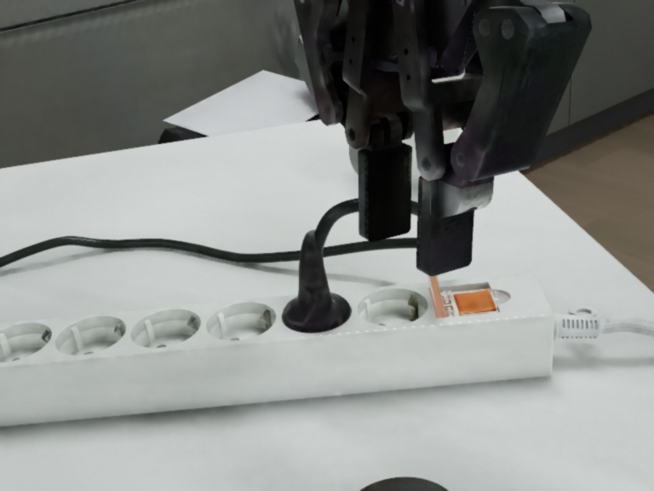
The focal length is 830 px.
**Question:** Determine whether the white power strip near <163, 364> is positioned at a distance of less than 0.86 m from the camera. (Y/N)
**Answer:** Y

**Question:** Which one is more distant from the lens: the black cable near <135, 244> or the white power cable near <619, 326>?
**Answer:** The black cable

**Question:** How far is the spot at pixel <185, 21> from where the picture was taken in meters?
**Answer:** 1.650 m

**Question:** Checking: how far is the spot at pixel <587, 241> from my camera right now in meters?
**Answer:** 0.587 m

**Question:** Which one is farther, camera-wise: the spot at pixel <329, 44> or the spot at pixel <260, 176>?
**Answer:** The spot at pixel <260, 176>

